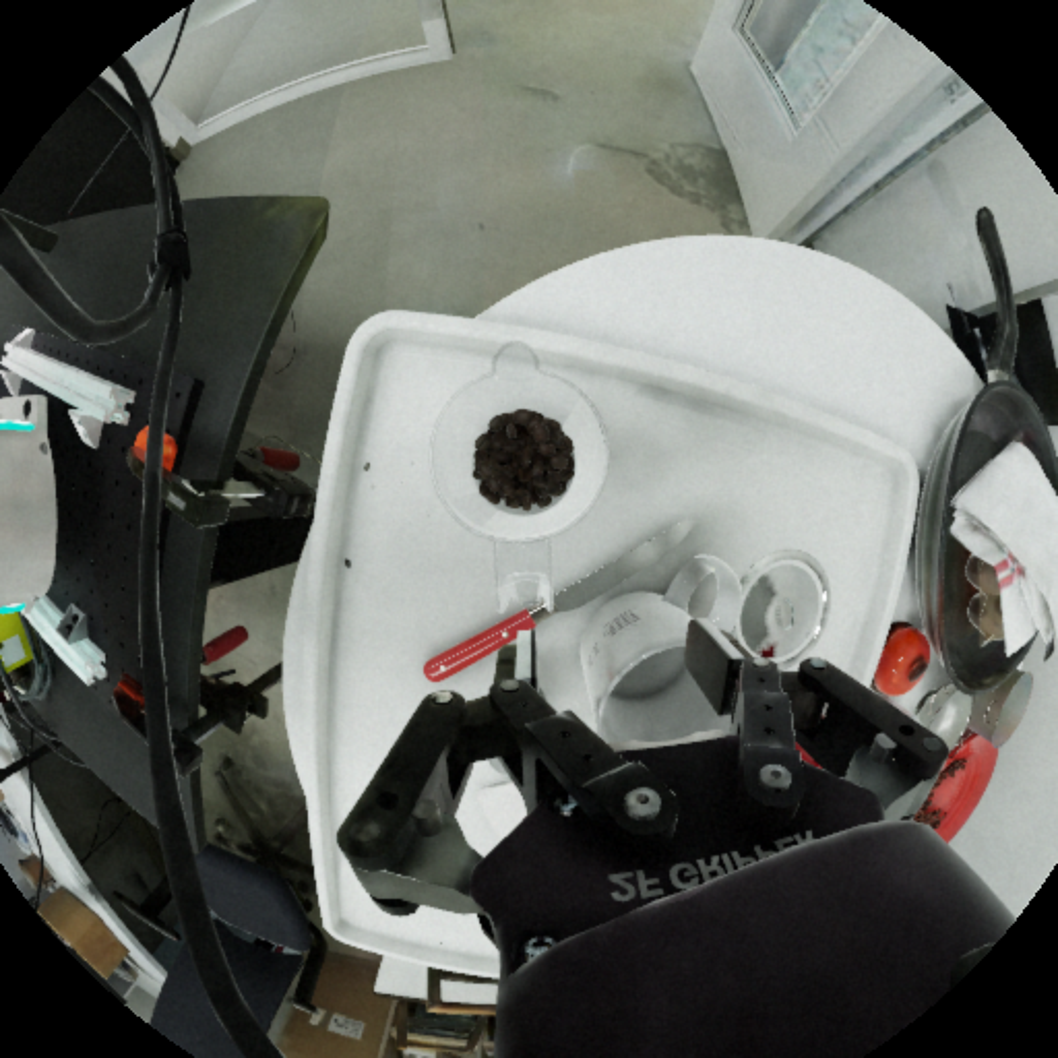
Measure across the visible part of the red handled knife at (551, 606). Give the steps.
Real span ≈ 20.1 cm
Edges: (425, 675), (685, 534)
Span in the image = √((685 - 425)² + (675 - 534)²) = 296 px
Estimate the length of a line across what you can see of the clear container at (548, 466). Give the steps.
Real span ≈ 8.1 cm
Edges: (452, 516), (607, 436)
Span in the image = √((607 - 452)² + (516 - 436)²) = 174 px
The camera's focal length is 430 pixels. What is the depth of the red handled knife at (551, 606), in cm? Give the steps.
Distance = focal length · real span / span in the image = 430 · 20.1 / 296 = 29.2 cm
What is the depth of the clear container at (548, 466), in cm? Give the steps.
Distance = focal length · real span / span in the image = 430 · 8.1 / 174 = 20.0 cm
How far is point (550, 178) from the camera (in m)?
0.921
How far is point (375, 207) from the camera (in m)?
0.935
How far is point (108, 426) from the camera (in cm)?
21.2
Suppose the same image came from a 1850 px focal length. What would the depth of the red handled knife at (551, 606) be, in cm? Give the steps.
Distance = focal length · real span / span in the image = 1850 · 20.1 / 296 = 125.6 cm
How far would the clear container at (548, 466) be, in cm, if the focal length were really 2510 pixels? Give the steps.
Distance = focal length · real span / span in the image = 2510 · 8.1 / 174 = 116.8 cm
